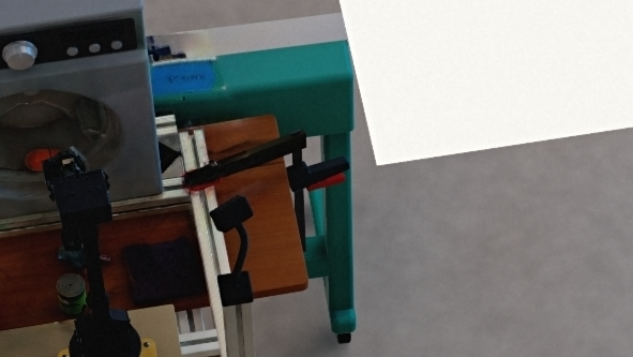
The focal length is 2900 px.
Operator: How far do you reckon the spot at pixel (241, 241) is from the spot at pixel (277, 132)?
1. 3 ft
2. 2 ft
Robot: 2. 2 ft
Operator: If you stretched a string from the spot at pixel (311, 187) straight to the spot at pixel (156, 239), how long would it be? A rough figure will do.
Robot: 1 ft.
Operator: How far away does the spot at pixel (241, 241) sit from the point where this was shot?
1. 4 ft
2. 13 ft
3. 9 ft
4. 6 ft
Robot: 2. 13 ft
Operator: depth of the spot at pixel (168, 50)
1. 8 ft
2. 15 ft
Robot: 2. 15 ft
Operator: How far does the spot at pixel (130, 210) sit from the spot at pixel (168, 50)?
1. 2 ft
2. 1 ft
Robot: 2. 1 ft
